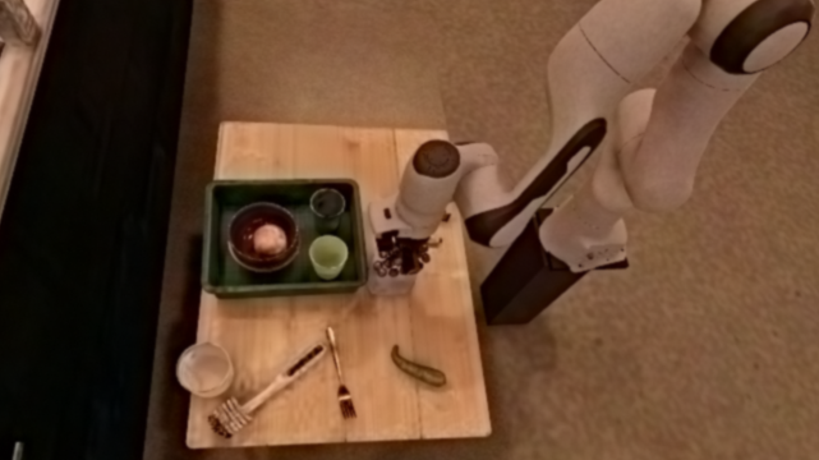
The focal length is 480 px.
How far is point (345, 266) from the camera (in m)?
1.087
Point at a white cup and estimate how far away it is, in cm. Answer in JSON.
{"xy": [203, 359], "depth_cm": 95.5}
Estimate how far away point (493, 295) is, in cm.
149.7
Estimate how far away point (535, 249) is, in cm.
121.1
